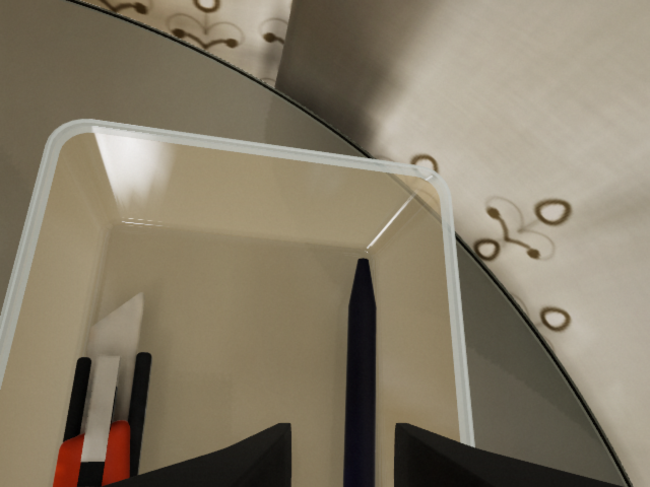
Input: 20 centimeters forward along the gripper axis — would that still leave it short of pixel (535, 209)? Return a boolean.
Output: False
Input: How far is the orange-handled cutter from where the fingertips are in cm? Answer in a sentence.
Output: Measured from the fingertips, the orange-handled cutter is 7.4 centimeters away.
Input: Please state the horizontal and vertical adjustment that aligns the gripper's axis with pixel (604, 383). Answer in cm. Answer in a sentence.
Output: Aligning the claw with pixel (604, 383) in the gripper's own frame takes 10.1 centimeters right and 1.9 centimeters down.
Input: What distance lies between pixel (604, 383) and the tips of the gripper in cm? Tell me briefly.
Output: Straight-line range from the fingertips to pixel (604, 383): 12.9 centimeters.
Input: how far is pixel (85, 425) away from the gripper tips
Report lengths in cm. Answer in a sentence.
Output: Measured at the fingertips, my distance to pixel (85, 425) is 7.8 centimeters.
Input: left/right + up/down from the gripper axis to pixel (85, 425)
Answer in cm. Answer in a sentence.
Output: To center pixel (85, 425) on the tool axis, the gripper moves 7.1 centimeters left and 1.1 centimeters down.
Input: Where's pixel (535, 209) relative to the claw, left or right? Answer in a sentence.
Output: In this image, pixel (535, 209) sits on the gripper's right.
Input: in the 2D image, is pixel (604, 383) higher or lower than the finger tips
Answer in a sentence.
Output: In the 2D image, pixel (604, 383) appears higher than the finger tips.
